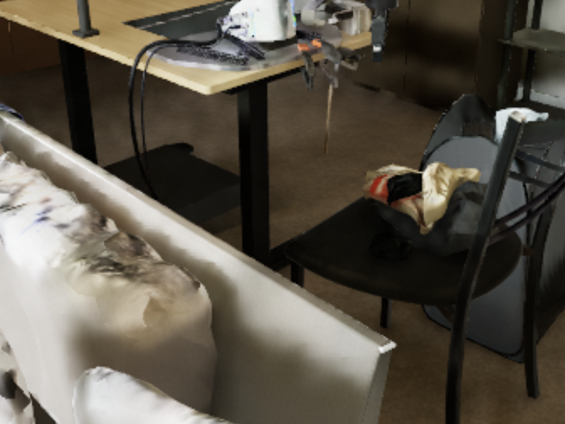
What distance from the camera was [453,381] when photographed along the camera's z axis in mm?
1681

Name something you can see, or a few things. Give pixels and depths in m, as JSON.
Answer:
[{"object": "tall shelves", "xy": [527, 37], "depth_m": 3.569}, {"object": "beige cloth", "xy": [443, 177], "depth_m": 1.817}, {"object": "black chair", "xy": [357, 227], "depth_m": 1.887}]

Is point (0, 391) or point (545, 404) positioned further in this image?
point (545, 404)

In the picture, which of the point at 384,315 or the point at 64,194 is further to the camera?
the point at 384,315

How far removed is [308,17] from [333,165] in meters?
1.131

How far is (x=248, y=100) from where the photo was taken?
213.7cm

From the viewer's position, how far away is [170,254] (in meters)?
1.263

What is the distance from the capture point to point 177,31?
2421mm

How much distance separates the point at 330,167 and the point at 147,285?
2275mm

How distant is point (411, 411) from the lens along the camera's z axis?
2.028m

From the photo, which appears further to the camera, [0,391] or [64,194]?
[64,194]

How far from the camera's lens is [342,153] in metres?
3.444

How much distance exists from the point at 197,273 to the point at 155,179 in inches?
63.27

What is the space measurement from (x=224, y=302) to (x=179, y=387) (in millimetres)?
136

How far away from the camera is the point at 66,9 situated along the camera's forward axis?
105.30 inches

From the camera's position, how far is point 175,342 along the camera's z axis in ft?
3.593

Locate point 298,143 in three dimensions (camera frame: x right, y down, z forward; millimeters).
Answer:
(71, -303, 3546)

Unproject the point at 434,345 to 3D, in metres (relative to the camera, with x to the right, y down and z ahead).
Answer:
(0.429, 0.376, 2.261)
